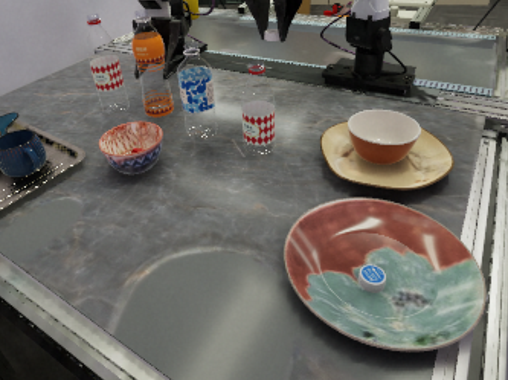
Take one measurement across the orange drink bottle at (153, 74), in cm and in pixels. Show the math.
Actual span ≈ 21.9 cm
Edges: (140, 10), (162, 117)
Apparent span = √((162 − 140)² + (117 − 10)²) = 109 px
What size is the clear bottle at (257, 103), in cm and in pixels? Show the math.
Actual span ≈ 17.2 cm
Edges: (256, 59), (259, 155)
Apparent span = √((259 − 256)² + (155 − 59)²) = 96 px
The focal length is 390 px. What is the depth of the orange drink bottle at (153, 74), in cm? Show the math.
Depth = focal length × actual span / apparent span = 390 × 21.9 / 109 = 78.4 cm
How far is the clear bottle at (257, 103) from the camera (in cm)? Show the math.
Depth = focal length × actual span / apparent span = 390 × 17.2 / 96 = 69.9 cm
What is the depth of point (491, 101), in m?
0.811
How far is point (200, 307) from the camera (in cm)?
45.8
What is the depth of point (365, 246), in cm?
50.7
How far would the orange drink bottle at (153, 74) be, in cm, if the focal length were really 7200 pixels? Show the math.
Depth = focal length × actual span / apparent span = 7200 × 21.9 / 109 = 1446.6 cm
